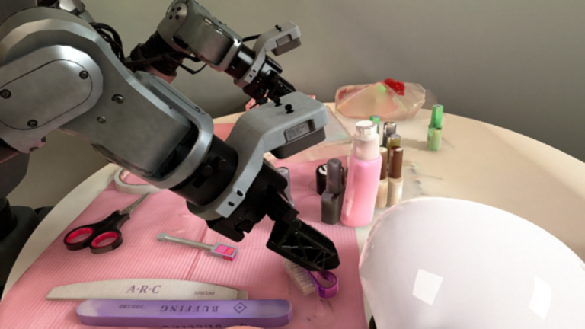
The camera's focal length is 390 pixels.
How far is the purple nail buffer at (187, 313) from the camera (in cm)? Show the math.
Real span: about 18.1 cm
Endpoints: (77, 313), (292, 314)
Span in pixels = sqrt((292 - 77)^2 + (314 - 313)^2) = 215 px
Depth = focal length * real span / span in pixels = 390 * 18.1 / 215 = 32.8 cm
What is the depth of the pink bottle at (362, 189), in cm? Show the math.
Real span: about 3.3 cm
Endpoints: (345, 187), (376, 191)
Span in pixels = sqrt((376 - 345)^2 + (191 - 187)^2) = 31 px
Depth = focal length * real span / span in pixels = 390 * 3.3 / 31 = 41.5 cm
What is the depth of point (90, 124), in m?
0.21
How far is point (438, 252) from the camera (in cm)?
23.8
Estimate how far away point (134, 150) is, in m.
0.22
